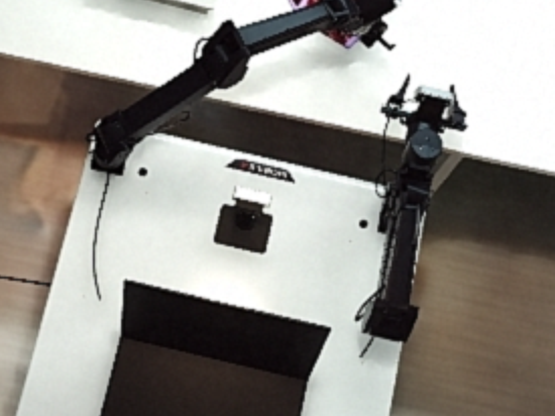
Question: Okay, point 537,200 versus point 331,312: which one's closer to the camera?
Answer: Point 331,312

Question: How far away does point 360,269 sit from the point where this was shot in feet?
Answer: About 7.7 ft

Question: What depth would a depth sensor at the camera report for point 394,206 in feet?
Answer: About 7.4 ft

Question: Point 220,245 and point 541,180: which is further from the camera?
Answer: Point 541,180

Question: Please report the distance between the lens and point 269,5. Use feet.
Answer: About 8.2 ft

